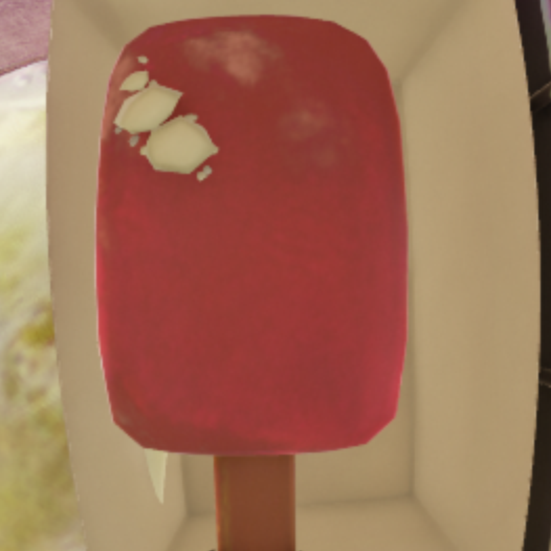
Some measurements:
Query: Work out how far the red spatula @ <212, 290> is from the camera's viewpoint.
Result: The depth is 3.9 inches.
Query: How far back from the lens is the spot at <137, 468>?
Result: Estimated at 9.5 inches.
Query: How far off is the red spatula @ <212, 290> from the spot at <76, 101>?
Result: Around 5.8 inches.
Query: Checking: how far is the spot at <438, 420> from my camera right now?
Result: 11.0 inches from the camera.
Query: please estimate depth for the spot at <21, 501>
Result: 8.7 inches, roughly.
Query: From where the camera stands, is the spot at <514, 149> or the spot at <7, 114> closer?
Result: Closer: the spot at <514, 149>
